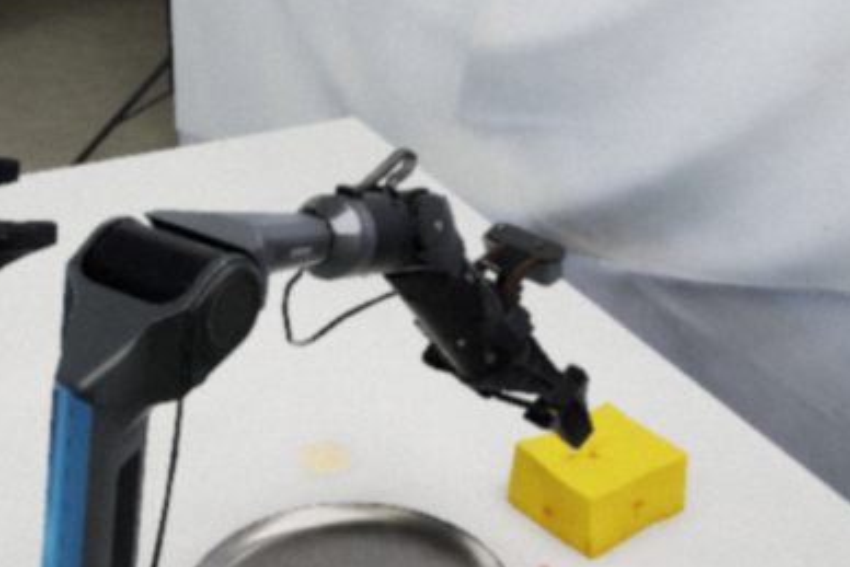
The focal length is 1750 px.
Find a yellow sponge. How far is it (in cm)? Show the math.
Location: (599, 504)
Edges: (535, 437), (659, 520)
Size in pixels = √((659 − 535)² + (520 − 437)²) = 149 px
Actual size ≈ 13.1 cm
Depth = focal length × actual size / size in pixels = 1750 × 13.1 / 149 = 153.9 cm
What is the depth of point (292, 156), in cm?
218.7
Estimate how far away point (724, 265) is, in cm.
207.1
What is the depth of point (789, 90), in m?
1.920
